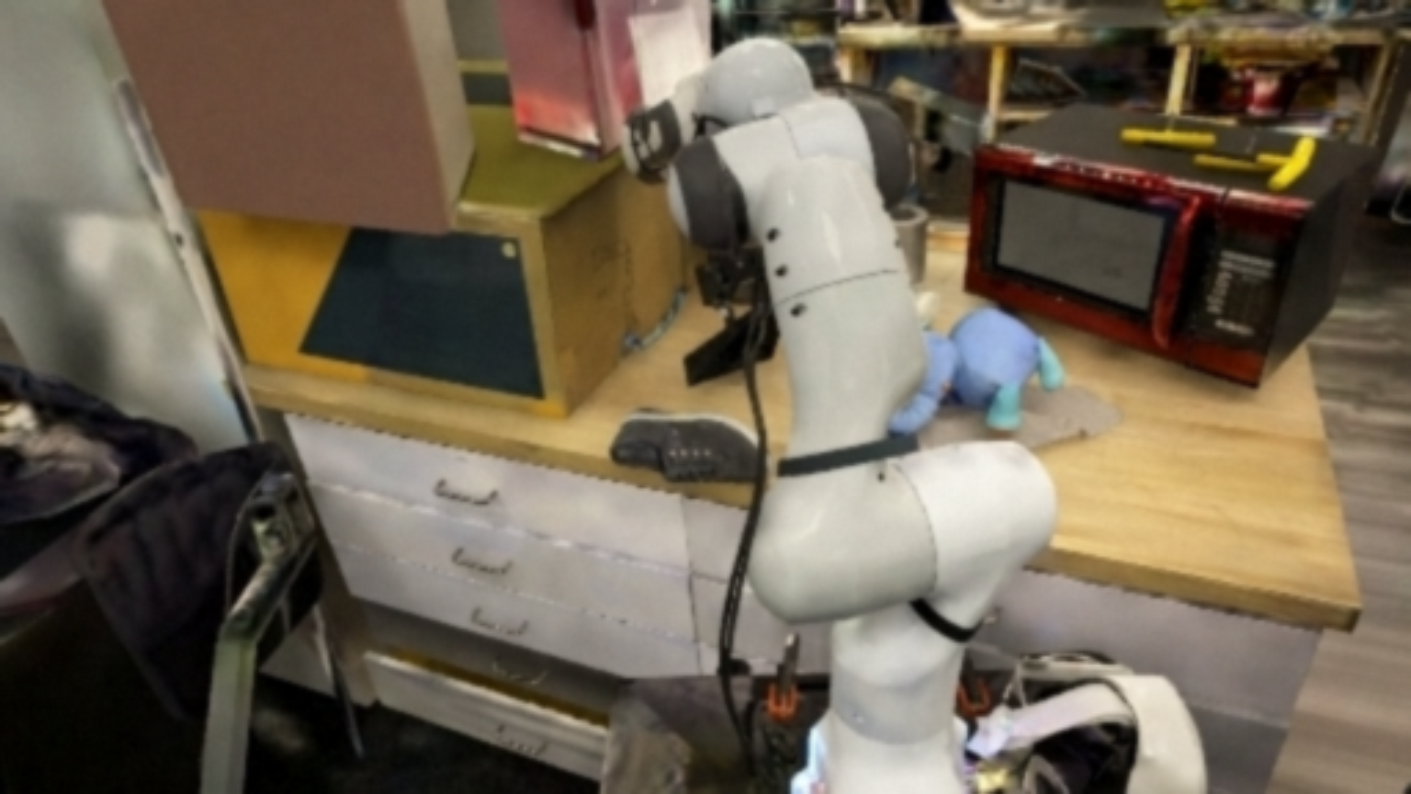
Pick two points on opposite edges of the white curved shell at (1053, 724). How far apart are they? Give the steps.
Actual span ≈ 21.1 cm
Edge pixels: (975, 718), (1198, 737)
Span in the image = √((1198 - 975)² + (737 - 718)²) = 224 px
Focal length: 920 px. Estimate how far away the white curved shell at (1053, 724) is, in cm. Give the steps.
Depth = focal length × actual span / span in the image = 920 × 21.1 / 224 = 86.7 cm
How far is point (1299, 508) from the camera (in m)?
1.11
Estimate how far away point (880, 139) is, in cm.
78.1
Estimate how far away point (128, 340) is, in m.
1.70
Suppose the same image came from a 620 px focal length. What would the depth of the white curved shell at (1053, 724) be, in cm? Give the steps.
Depth = focal length × actual span / span in the image = 620 × 21.1 / 224 = 58.4 cm
